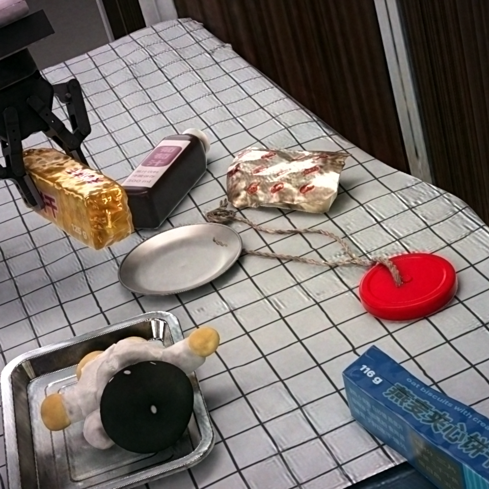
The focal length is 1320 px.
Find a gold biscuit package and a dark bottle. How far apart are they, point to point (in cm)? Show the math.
Gold biscuit package: at (89, 195), depth ≈ 124.3 cm
Dark bottle: at (159, 187), depth ≈ 146.0 cm
Difference in the image plane ≈ 4.2 cm
Depth difference = 146.0 - 124.3 = 21.7 cm
Straight-line distance = sqrt(difference in the image plane^2 + depth difference^2) = sqrt(4.2^2 + 21.7^2) = 22.1 cm
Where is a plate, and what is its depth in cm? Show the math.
Pixel: (179, 267)
Opposite edges: (118, 279), (241, 238)
Span in pixels = sqrt((241 - 118)^2 + (279 - 238)^2) = 130 px
Physical span ≈ 13.4 cm
Distance = focal length * physical span / span in pixels = 1320 * 13.4 / 130 = 136.1 cm
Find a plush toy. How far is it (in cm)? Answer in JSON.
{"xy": [133, 375], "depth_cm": 110.0}
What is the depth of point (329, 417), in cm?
112.4
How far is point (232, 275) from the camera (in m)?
1.351
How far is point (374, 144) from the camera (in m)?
1.830
